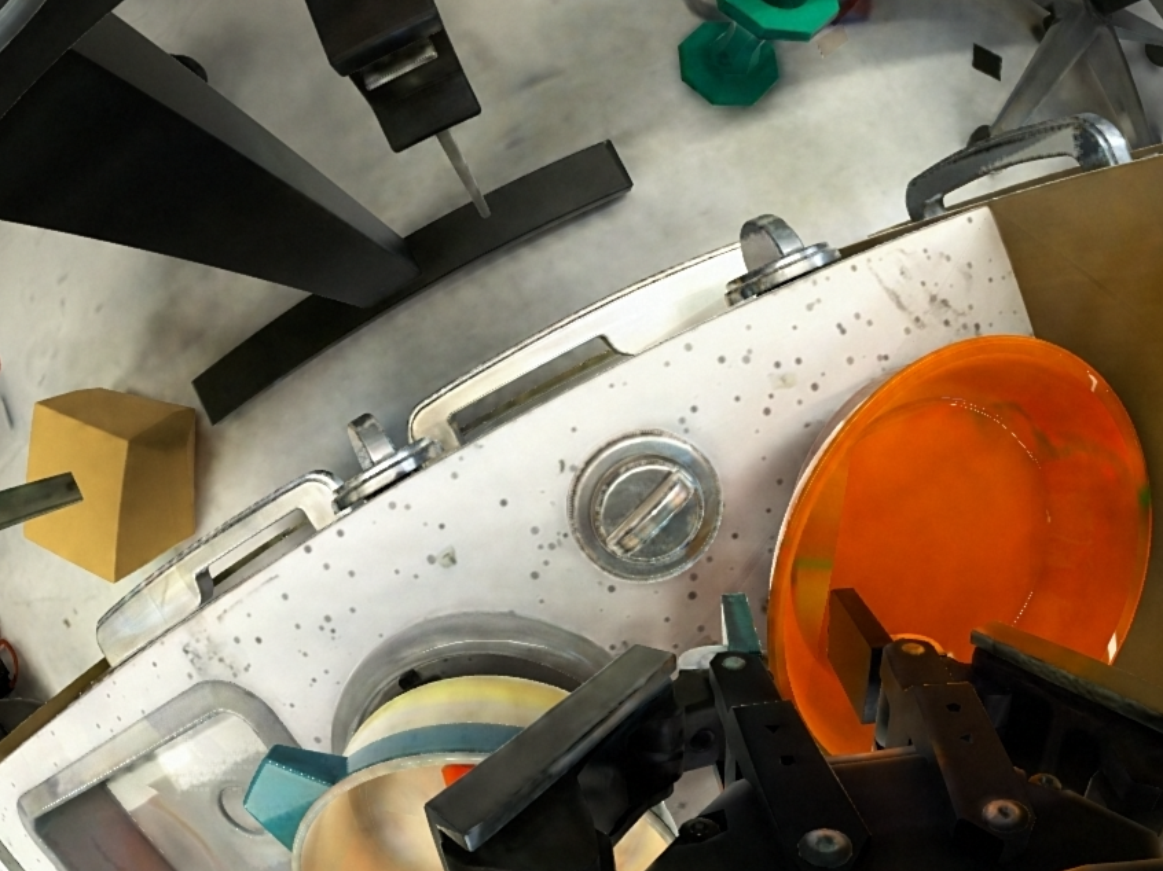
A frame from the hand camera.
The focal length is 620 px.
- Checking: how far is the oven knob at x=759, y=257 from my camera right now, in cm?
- 24.9 cm
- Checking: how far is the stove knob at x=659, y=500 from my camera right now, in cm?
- 19.4 cm
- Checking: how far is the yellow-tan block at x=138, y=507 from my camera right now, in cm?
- 55.6 cm
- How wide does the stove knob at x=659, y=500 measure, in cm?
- 3.7 cm
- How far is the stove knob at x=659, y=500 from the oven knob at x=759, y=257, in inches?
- 5.1 in
